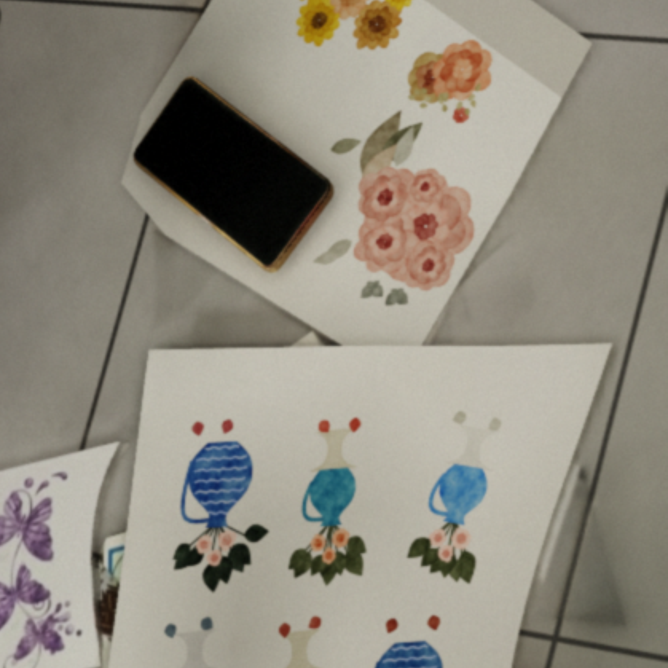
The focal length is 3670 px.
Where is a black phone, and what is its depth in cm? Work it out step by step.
Position in the image: (222, 190)
Endpoints: (199, 216), (265, 131)
Span in the image = √((265 − 199)² + (216 − 131)²) = 108 px
Real span ≈ 7.7 cm
Depth = focal length × real span ÷ span in the image = 3670 × 7.7 ÷ 108 = 261.7 cm
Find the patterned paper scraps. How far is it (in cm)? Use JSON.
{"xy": [113, 546], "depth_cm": 258.7}
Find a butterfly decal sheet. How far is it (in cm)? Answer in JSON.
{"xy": [48, 579], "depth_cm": 260.9}
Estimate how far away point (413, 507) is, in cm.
245.7
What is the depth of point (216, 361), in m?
2.577
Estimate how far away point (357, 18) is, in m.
2.609
